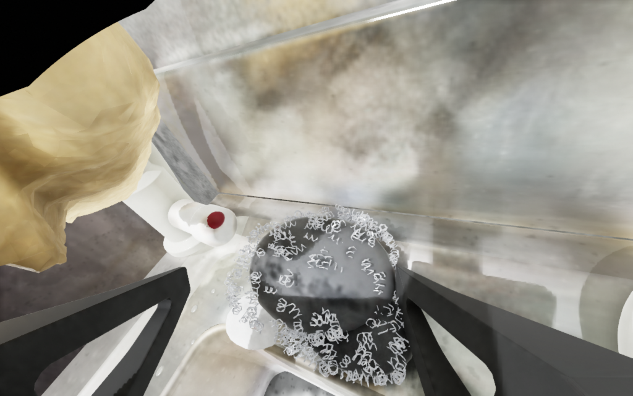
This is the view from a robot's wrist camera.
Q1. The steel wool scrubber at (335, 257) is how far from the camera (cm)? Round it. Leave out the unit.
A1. 11

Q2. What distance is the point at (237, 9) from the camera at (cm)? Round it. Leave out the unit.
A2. 13

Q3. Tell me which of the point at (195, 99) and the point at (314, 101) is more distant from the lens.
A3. point at (195, 99)

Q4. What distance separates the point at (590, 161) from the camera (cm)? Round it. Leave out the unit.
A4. 10

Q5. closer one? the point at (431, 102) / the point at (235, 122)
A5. point at (431, 102)

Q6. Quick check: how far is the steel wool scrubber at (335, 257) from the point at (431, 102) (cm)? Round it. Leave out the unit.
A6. 8

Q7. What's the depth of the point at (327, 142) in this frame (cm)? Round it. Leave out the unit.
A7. 15

